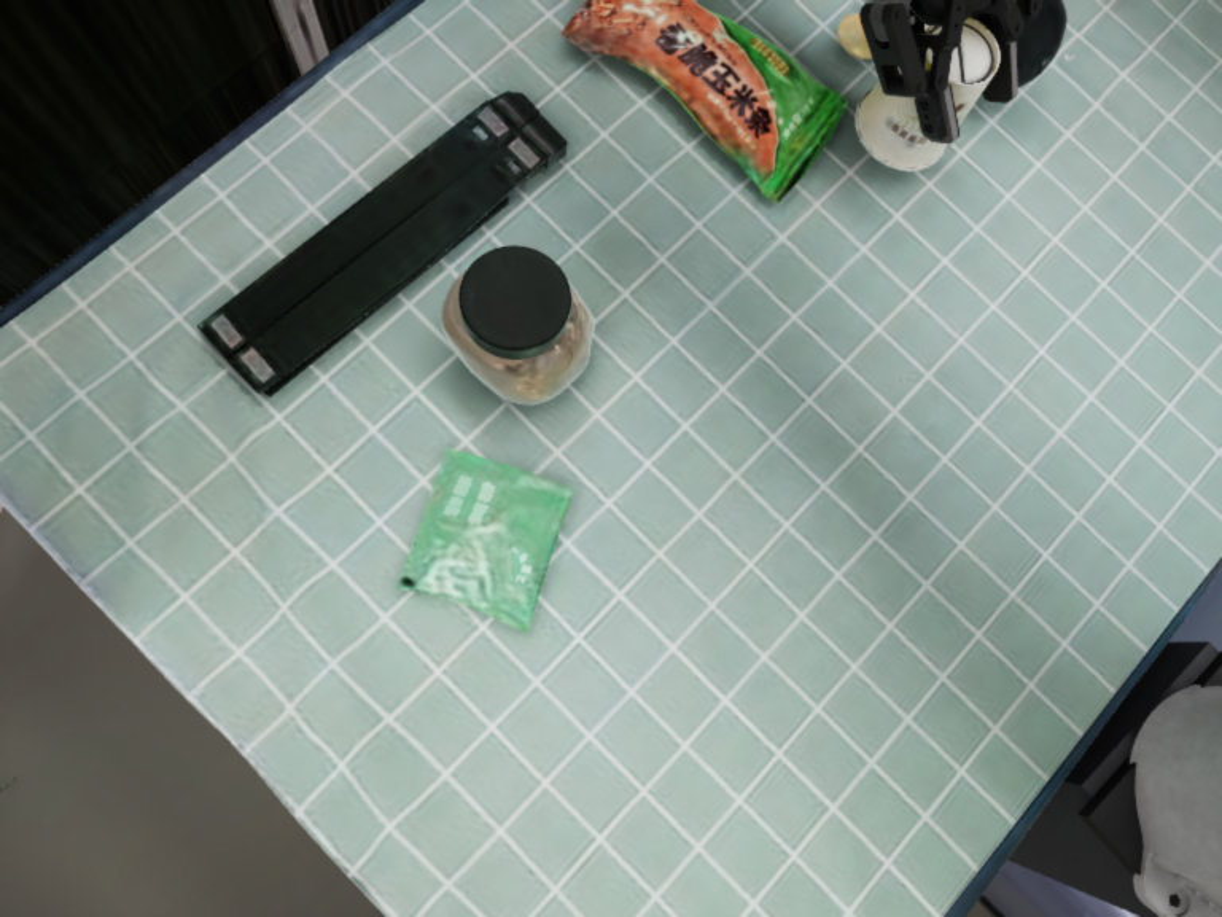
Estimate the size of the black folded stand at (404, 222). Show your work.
Physical span ≈ 26.9 cm
Edges: (230, 364), (540, 113)
Apparent span = sqrt((540 - 230)^2 + (364 - 113)^2) = 399 px
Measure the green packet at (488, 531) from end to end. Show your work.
Physical span ≈ 9.3 cm
Edges: (463, 604), (512, 466)
Apparent span = sqrt((512 - 463)^2 + (604 - 466)^2) = 146 px
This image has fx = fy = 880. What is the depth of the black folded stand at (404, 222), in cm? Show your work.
Distance = focal length * physical span / apparent span = 880 * 26.9 / 399 = 59.3 cm
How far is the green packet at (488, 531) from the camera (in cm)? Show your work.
Distance = focal length * physical span / apparent span = 880 * 9.3 / 146 = 56.1 cm
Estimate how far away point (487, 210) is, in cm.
59.7
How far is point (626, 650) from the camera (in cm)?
55.8
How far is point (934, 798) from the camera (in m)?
0.560
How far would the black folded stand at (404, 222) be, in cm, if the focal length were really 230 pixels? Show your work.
Distance = focal length * physical span / apparent span = 230 * 26.9 / 399 = 15.5 cm
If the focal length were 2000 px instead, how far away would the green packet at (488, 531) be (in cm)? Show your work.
Distance = focal length * physical span / apparent span = 2000 * 9.3 / 146 = 127.4 cm
